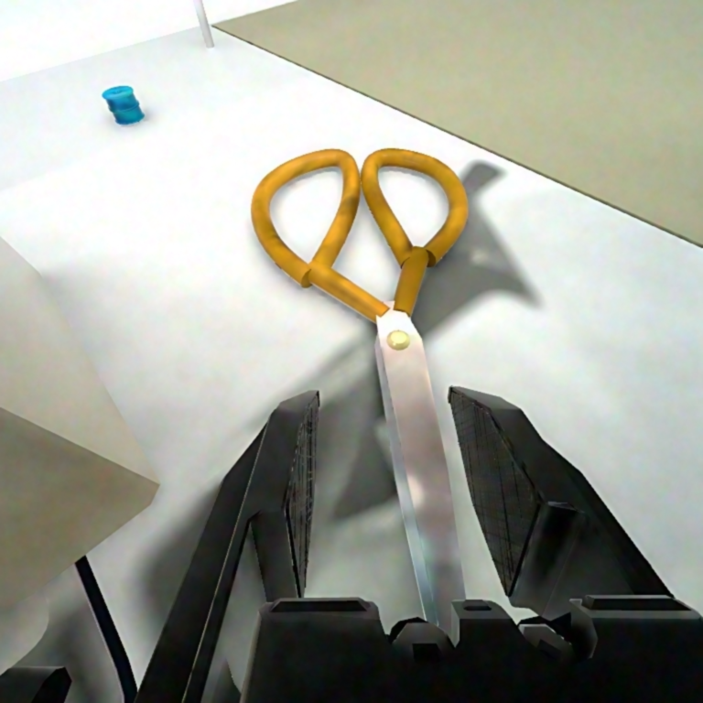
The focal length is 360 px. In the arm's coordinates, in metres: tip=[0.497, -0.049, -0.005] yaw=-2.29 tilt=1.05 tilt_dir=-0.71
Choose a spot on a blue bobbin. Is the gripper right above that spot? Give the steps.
Blue bobbin: pixel (126, 114)
Going straight down, the gripper lands at: (385, 409)
Offset right in the image ≈ -0.166 m
Offset up in the image ≈ 0.228 m
Image right, in the arm's axes = (cos(yaw), sin(yaw)) = (cos(-2.29), sin(-2.29)) = (-0.659, -0.752)
Image up, in the arm's axes = (-sin(yaw), cos(yaw)) = (0.752, -0.659)
Move = offset right × image right + offset up × image up = -0.166 × (-0.659, -0.752) + 0.228 × (0.752, -0.659) = (0.281, -0.025) m
New position = tip + move = (0.497, -0.049) + (0.281, -0.025) = (0.778, -0.074) m
Distance to move = √(0.281² + (-0.025)²) = 0.282 m
Lined up (within 0.02 m)? 0.282 ≥ 0.02, so no
